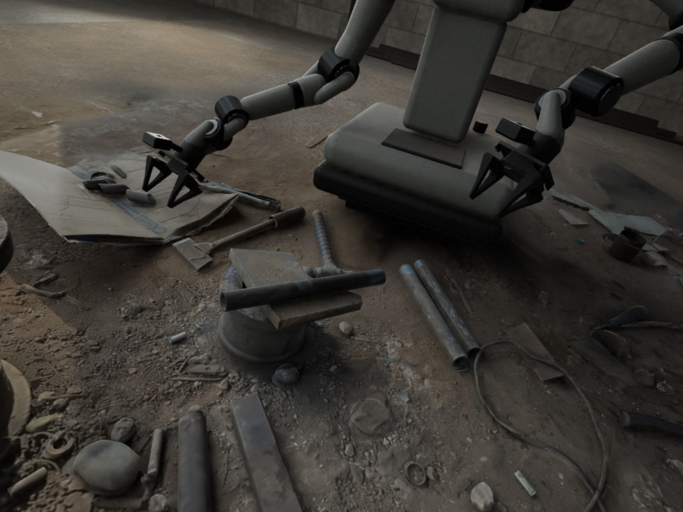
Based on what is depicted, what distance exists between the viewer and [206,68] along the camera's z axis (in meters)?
2.06

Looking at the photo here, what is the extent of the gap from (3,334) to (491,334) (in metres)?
0.83

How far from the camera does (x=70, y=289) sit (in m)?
0.69

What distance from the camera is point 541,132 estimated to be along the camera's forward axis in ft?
2.13

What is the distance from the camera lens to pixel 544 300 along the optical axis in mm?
936

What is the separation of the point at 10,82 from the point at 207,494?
1.61 m

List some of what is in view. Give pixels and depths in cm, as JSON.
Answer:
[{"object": "grey pipe", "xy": [457, 325], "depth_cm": 75.9}, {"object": "light grey stone", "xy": [481, 497], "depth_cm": 52.3}, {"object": "steel bar", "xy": [257, 436], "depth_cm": 51.0}, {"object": "smooth grey stone", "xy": [109, 455], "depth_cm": 45.2}]

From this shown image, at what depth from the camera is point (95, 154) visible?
108.0cm

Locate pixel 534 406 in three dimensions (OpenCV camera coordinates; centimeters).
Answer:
(32.4, 25.3, 67.2)

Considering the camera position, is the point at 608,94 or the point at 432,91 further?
the point at 432,91

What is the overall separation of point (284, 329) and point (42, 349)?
0.34 metres

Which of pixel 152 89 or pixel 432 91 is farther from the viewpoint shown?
pixel 152 89

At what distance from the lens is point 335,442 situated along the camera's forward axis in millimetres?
558

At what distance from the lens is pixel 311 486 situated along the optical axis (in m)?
0.50

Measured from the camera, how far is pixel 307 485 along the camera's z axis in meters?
0.50

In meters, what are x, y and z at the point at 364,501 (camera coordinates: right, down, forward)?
(0.029, 0.311, 0.509)

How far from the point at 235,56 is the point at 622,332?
241.2cm

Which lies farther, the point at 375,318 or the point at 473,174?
the point at 473,174
